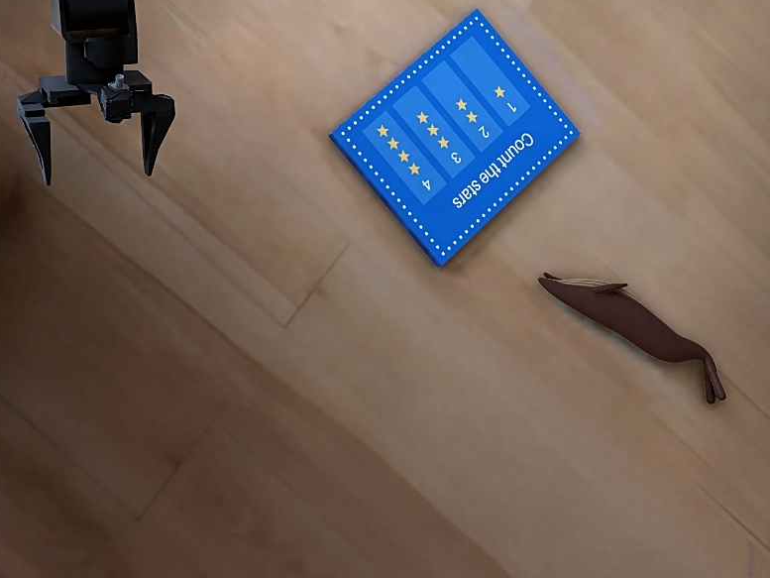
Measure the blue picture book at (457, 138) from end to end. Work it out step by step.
True size ~ 22.0 cm
Endpoints: (401, 72), (510, 200)
Size in the image = sqrt((510 - 401)**2 + (200 - 72)**2) = 168 px
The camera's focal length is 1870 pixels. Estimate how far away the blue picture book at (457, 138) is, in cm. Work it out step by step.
Distance from the camera = focal length * true size / size in the image = 1870 * 22.0 / 168 = 244.9 cm
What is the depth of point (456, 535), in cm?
229.8
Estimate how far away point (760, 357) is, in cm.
255.7
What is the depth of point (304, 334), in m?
2.299
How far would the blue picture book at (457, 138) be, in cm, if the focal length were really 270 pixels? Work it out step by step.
Distance from the camera = focal length * true size / size in the image = 270 * 22.0 / 168 = 35.4 cm
